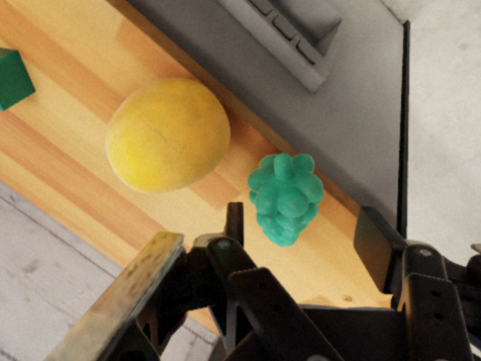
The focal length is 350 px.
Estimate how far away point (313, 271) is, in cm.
26.8
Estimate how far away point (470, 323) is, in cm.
11.6
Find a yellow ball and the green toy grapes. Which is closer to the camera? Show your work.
Yellow ball: pixel (146, 129), depth ≈ 15.9 cm
Green toy grapes: pixel (278, 195), depth ≈ 17.9 cm
Comparison: 15.9 < 17.9
Closer to the camera: yellow ball
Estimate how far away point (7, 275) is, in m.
0.322
